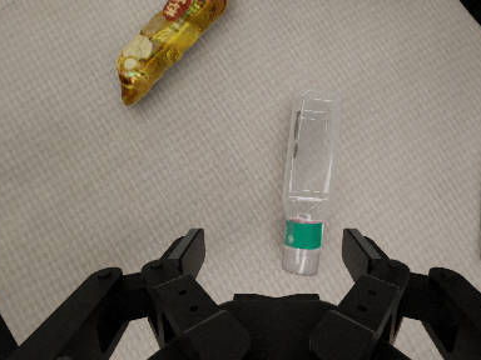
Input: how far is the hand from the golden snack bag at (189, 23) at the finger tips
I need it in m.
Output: 0.295
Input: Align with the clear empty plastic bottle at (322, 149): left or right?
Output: right
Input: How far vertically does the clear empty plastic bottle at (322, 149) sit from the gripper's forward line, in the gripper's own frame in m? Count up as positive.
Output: +0.046
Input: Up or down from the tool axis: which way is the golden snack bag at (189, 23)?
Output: up
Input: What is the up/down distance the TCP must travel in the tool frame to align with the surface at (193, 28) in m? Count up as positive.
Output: +0.193
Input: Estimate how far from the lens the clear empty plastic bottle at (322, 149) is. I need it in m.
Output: 0.259
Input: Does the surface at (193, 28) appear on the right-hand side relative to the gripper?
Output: No
